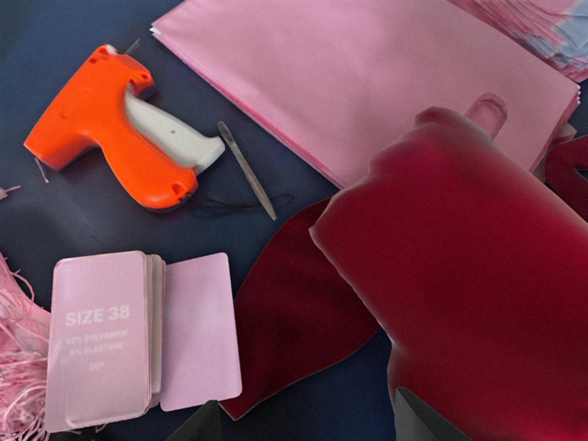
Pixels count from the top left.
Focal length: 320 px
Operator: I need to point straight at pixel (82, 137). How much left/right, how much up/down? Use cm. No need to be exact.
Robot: 15 cm left and 9 cm up
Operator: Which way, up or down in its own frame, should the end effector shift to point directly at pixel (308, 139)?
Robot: Up
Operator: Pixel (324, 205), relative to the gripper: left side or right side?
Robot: Right
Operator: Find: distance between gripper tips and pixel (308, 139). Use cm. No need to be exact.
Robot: 18 cm
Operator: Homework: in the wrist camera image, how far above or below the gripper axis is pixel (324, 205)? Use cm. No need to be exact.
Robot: 4 cm up
